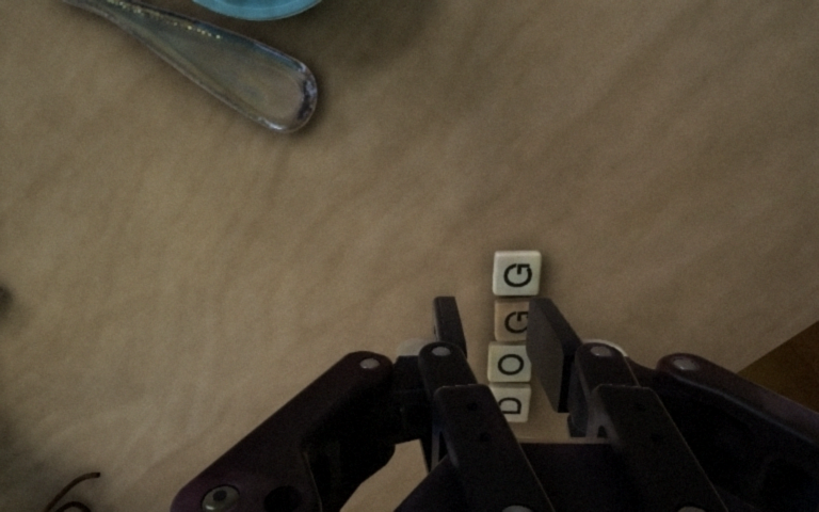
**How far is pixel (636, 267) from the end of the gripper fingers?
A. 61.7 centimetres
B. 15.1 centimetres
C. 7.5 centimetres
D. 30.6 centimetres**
C

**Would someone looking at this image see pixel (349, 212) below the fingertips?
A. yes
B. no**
B

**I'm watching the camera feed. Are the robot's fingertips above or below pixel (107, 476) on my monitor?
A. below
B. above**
B

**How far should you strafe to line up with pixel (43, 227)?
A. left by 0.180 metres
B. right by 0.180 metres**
A

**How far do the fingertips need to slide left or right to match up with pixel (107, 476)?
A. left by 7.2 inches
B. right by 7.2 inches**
A

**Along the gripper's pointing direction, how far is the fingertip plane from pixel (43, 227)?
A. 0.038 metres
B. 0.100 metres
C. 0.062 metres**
A

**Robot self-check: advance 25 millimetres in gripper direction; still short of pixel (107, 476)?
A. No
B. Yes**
B

